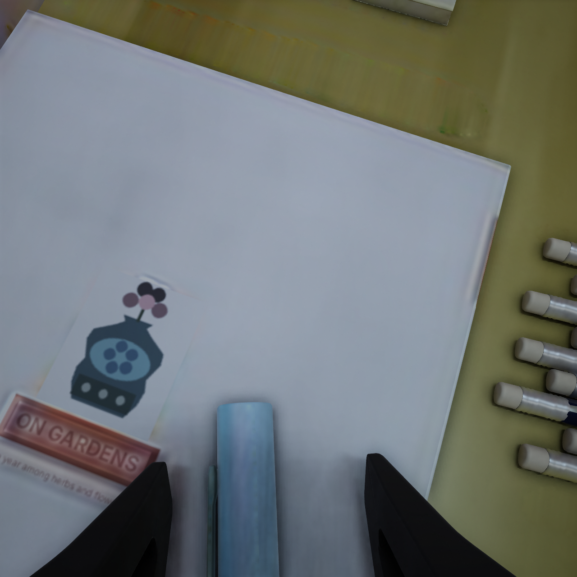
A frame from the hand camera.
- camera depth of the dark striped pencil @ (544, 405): 14.1 centimetres
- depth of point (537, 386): 15.0 centimetres
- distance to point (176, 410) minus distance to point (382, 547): 3.5 centimetres
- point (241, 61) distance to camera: 18.8 centimetres
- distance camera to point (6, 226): 14.8 centimetres
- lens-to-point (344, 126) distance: 16.2 centimetres
